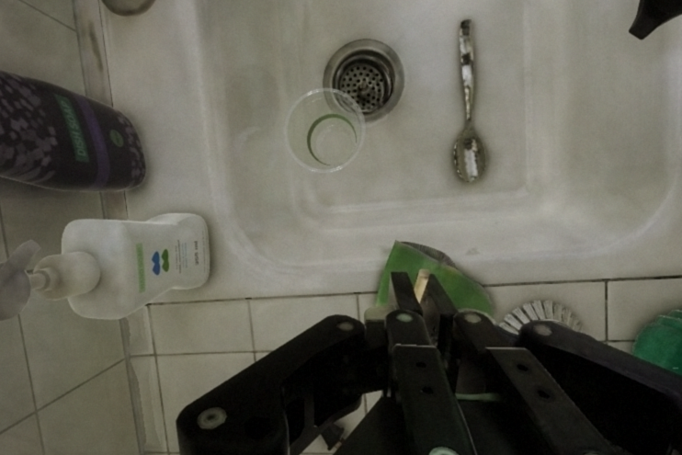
How far is the clear cup at pixel (x=349, y=135) away from the metal spoon at pixel (x=466, y=164)?
[A] 8.3 centimeters
[B] 16.5 centimeters
[B] 16.5 centimeters

The clear cup at pixel (x=349, y=135): how wide?
[A] 19.8 centimeters
[B] 9.5 centimeters
[B] 9.5 centimeters

Is the clear cup at pixel (x=349, y=135) or is the white soap bottle at pixel (x=139, y=251) the farther one from the camera?
[A] the white soap bottle
[B] the clear cup
[B] the clear cup

Camera distance of the metal spoon at pixel (x=466, y=164)?
[A] 53.7 centimeters
[B] 24.8 centimeters
[C] 36.5 centimeters
[D] 79.1 centimeters
[A] 53.7 centimeters

